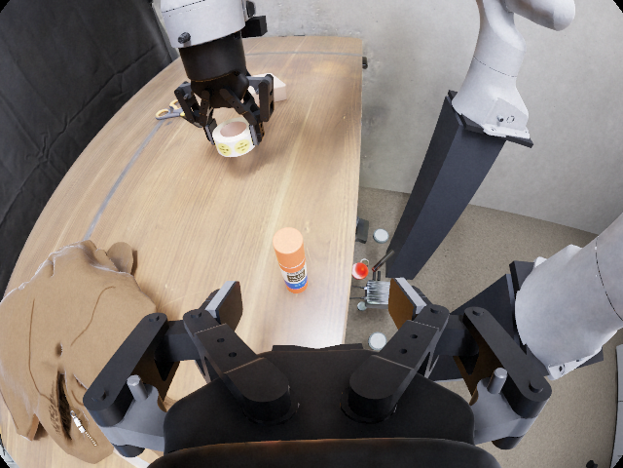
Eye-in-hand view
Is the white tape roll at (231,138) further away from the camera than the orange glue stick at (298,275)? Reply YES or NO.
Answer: YES
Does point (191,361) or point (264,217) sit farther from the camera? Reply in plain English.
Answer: As for point (191,361) and point (264,217), the farther away is point (264,217).
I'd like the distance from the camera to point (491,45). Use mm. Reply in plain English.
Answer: Point (491,45) is at a depth of 343 millimetres.
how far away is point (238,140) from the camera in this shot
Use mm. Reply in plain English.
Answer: From where the picture was taken, point (238,140) is about 333 millimetres away.
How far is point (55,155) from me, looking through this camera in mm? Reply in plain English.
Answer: In this image, the depth of point (55,155) is roughly 483 millimetres.
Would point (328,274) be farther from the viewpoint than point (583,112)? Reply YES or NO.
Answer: NO
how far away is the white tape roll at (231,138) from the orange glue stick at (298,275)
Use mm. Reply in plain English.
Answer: The vector from the orange glue stick at (298,275) to the white tape roll at (231,138) has a length of 211 millimetres.
